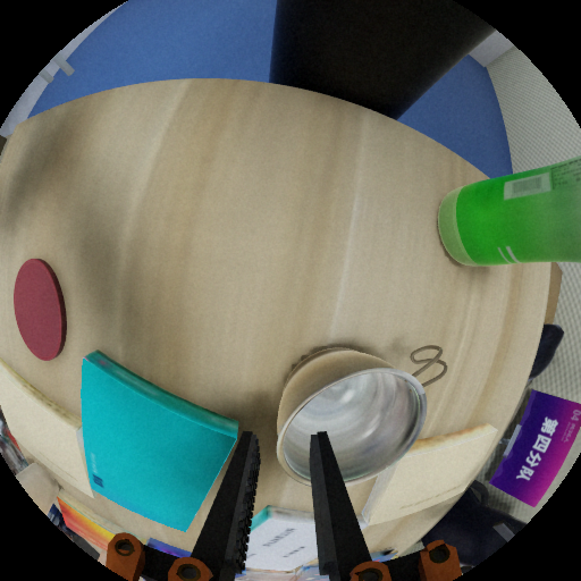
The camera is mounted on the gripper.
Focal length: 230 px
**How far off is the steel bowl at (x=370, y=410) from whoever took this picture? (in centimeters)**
14 centimeters

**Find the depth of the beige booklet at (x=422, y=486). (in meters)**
0.16 meters

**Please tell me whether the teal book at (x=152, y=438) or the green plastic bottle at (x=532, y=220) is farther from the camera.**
The teal book

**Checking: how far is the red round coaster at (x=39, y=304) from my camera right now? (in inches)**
4 inches

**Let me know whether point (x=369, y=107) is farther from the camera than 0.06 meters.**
Yes

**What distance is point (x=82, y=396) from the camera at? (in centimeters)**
11 centimeters

